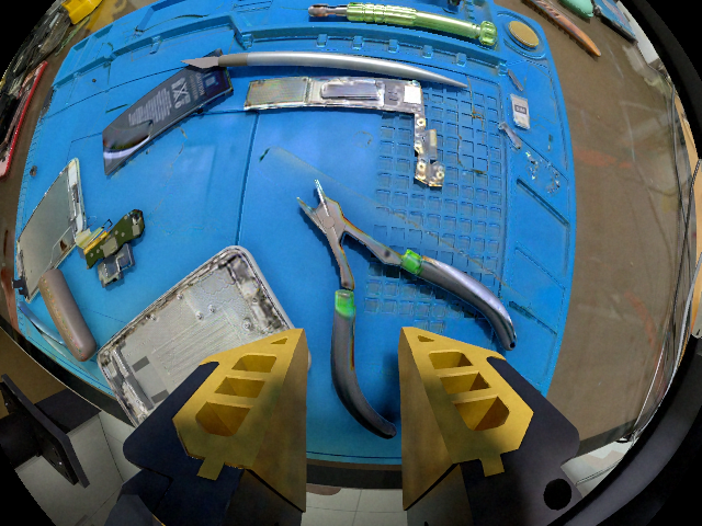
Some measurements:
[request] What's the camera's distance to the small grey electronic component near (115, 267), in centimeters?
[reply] 11
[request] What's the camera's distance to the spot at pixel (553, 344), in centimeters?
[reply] 12
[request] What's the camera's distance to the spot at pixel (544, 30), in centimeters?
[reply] 11
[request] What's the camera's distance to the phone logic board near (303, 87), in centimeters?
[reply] 11
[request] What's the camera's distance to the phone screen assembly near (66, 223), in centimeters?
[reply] 11
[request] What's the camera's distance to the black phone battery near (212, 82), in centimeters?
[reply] 11
